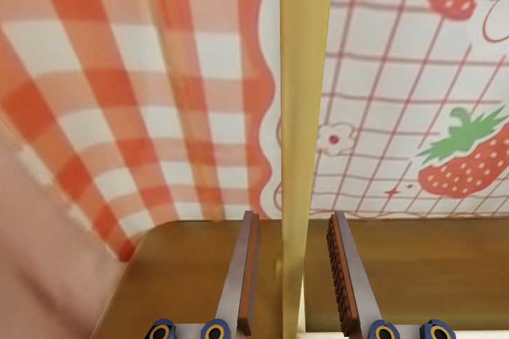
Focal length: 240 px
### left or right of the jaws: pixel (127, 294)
left

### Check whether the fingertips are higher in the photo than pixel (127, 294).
yes

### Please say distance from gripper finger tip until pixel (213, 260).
about 24.0 centimetres

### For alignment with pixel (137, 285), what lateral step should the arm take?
19.5 centimetres to the left

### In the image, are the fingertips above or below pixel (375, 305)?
above

